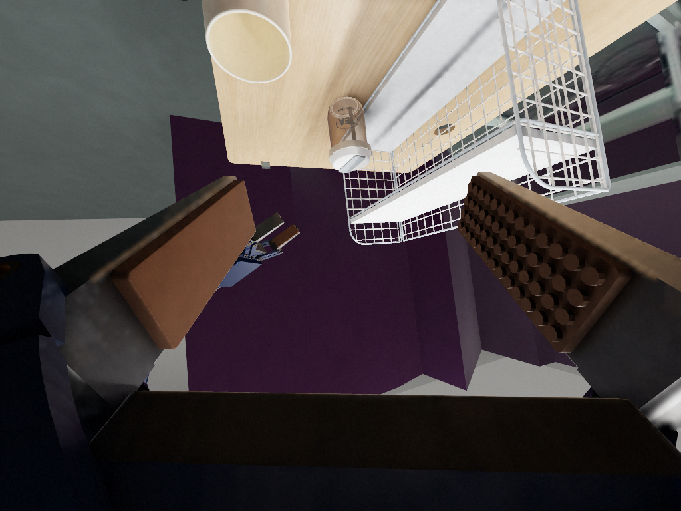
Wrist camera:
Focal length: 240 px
lateral move to align with the translucent brown cup seen at (347,113) (centimeters): 0.4 to the left
lateral correction for pixel (328,20): left
pixel (383,48) sideways correction (centimeters): 4.7 to the right
pixel (374,51) L/R of the gripper: right
end effector to the translucent brown cup seen at (347,113) axial (centimeters): 40.5
